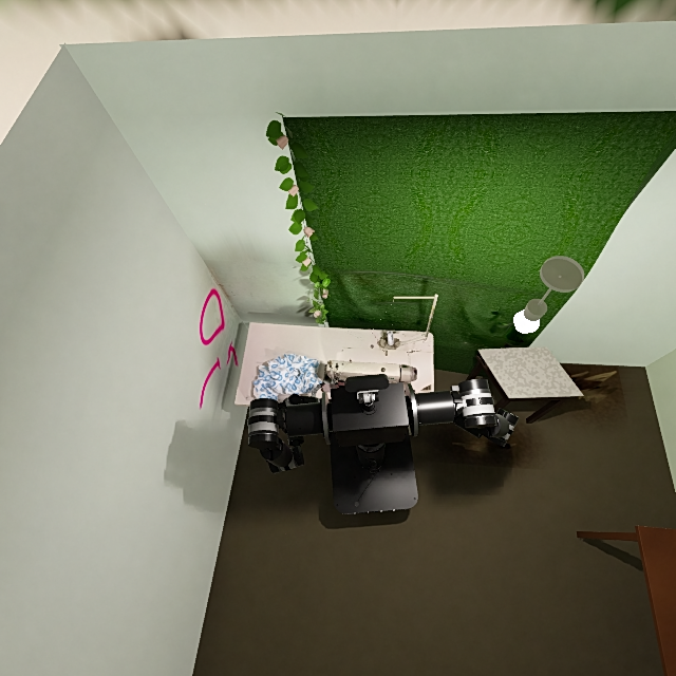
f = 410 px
[request] How far is the blue-patterned white fabric at pixel (302, 368) from the point at (273, 449)?
[reply] Around 0.86 m, point to point.
[request] The point at (419, 424) or the blue-patterned white fabric at pixel (302, 368), farther from camera?
[reply] Looks like the blue-patterned white fabric at pixel (302, 368).
[request] Seen from the camera, which is farther off, the point at (326, 135) or the point at (273, 449)?
[reply] The point at (273, 449) is farther.
